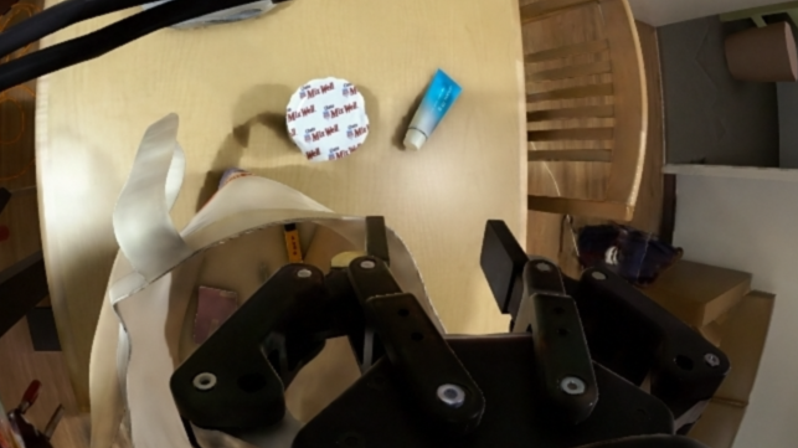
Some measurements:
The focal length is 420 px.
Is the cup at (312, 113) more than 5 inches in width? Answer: No
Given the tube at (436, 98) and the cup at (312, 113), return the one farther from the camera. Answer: The tube
